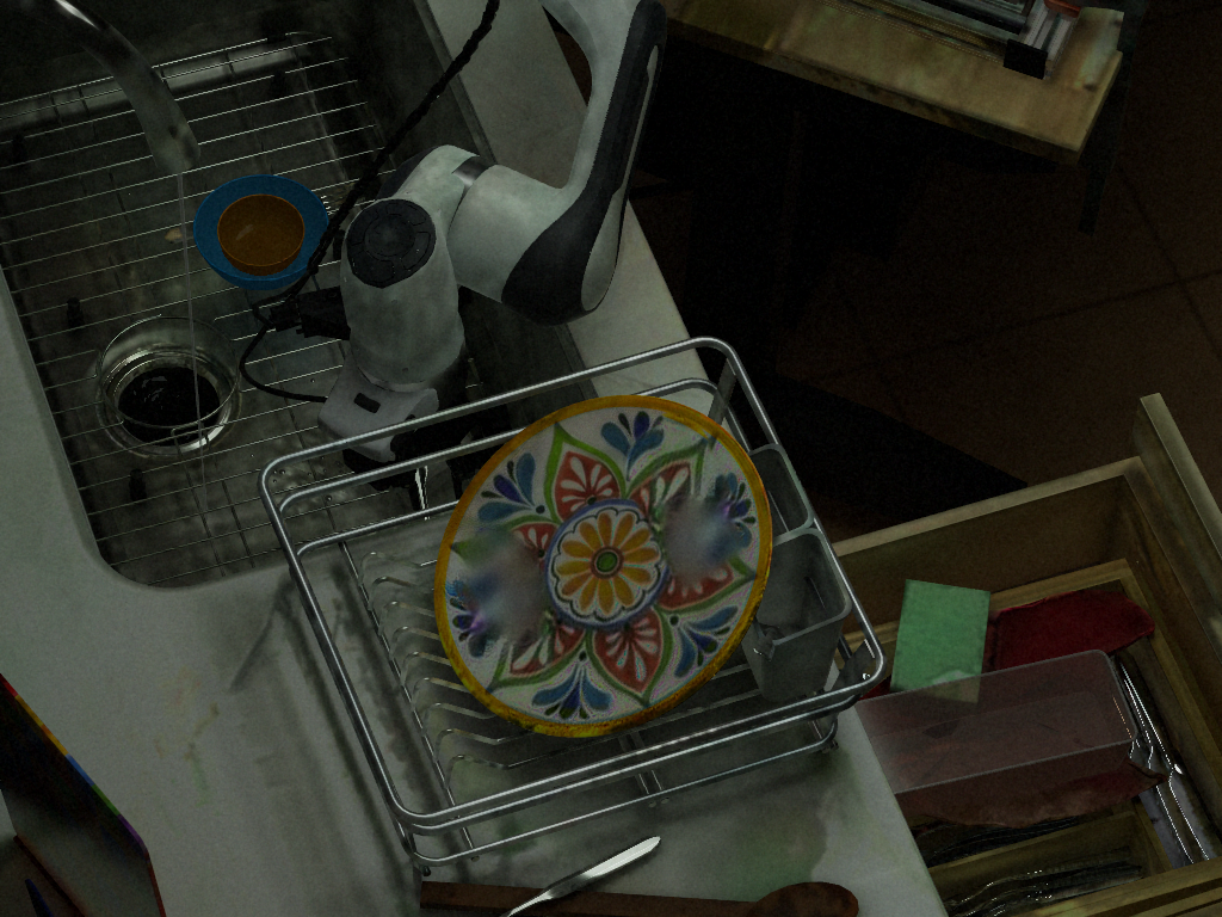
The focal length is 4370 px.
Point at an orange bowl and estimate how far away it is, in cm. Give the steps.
Location: (254, 233)
Edges: (217, 235), (304, 235)
Span in the image = 304 - 217 = 87 px
Actual span ≈ 7.4 cm
Distance from the camera = focal length × actual span / span in the image = 4370 × 7.4 / 87 = 371.7 cm
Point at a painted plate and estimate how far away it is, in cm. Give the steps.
Location: (590, 561)
Edges: (473, 695), (732, 436)
Span in the image = √((732 - 473)² + (695 - 436)²) = 366 px
Actual span ≈ 26.8 cm
Distance from the camera = focal length × actual span / span in the image = 4370 × 26.8 / 366 = 320.0 cm
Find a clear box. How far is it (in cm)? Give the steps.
Location: (946, 762)
Edges: (986, 673), (1013, 793)
Span in the image = √((1013 - 986)² + (793 - 673)²) = 123 px
Actual span ≈ 9.4 cm
Distance from the camera = focal length × actual span / span in the image = 4370 × 9.4 / 123 = 334.0 cm
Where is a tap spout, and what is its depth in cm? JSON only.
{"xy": [155, 99], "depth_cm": 317.5}
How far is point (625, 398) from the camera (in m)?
3.252
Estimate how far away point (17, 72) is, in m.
3.857
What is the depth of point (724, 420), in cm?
339.5
